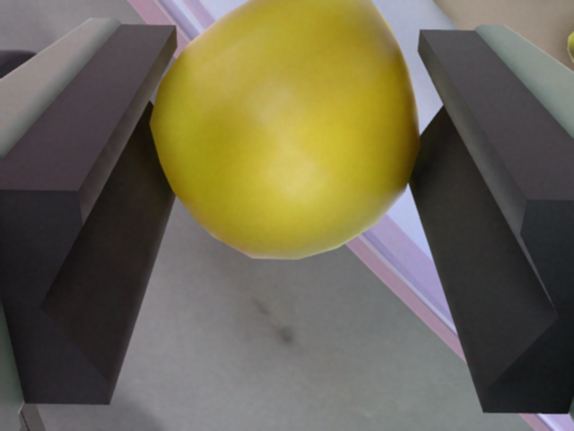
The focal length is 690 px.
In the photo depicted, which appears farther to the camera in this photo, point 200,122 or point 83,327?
point 200,122

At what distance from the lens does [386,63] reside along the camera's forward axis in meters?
0.086

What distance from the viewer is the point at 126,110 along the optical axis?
2.60 inches

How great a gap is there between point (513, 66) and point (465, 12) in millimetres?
372

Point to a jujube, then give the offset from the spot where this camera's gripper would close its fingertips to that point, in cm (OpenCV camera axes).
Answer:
(328,157), offset (0.4, 0.9, -1.7)

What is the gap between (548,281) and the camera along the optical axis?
2.13 inches

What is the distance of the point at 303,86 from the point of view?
0.260 ft

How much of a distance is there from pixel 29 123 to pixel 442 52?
4.9 centimetres

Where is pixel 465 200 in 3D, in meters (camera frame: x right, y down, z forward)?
(0.020, -0.002, 0.079)

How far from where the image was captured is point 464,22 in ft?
1.402

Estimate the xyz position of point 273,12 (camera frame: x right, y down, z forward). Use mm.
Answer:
(-2, -24, 82)

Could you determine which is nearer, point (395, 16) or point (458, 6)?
point (395, 16)

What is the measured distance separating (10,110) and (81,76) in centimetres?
1.3

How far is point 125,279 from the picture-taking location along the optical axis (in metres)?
0.070

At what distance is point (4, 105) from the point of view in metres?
0.064

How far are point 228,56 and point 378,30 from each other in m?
0.019

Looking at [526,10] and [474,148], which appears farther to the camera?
[526,10]

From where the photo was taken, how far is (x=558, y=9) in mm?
410
